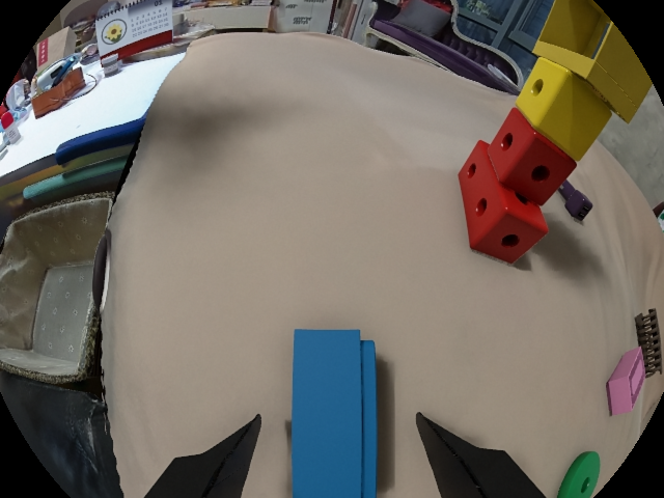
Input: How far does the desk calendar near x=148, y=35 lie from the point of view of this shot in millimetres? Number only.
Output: 385
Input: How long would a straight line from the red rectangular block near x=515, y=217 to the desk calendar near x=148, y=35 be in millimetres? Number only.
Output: 910
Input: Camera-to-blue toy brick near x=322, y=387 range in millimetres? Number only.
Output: 61
